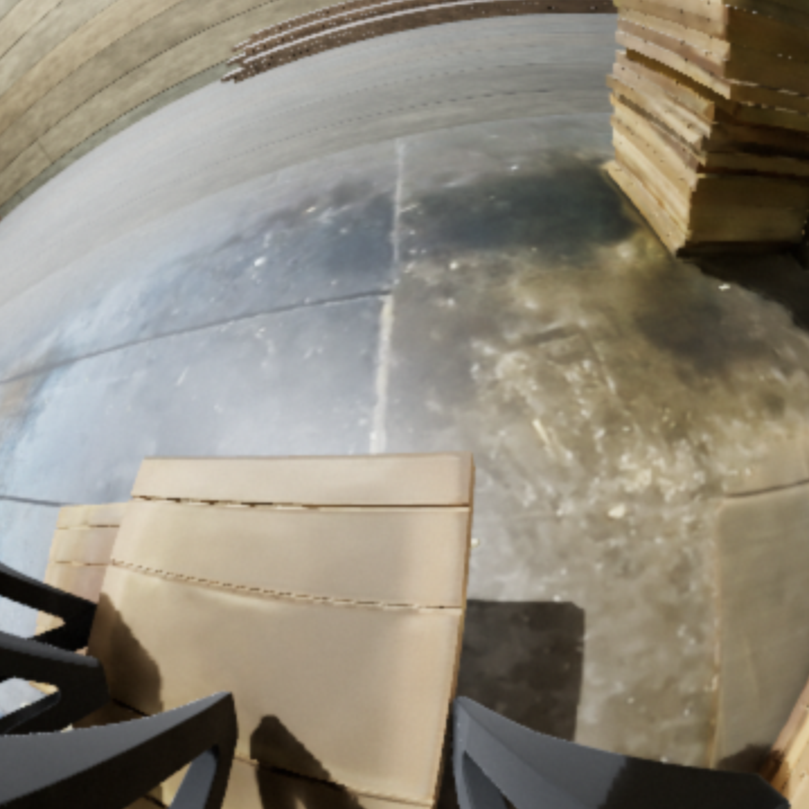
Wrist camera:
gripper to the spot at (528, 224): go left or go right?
right

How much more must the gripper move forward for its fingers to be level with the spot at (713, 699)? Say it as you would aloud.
twenty-seven millimetres

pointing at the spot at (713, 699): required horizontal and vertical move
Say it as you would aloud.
right by one hundred fifty-two millimetres and down by forty-five millimetres

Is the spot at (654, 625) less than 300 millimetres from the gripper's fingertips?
yep

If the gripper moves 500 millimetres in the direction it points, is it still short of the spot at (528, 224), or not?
nope

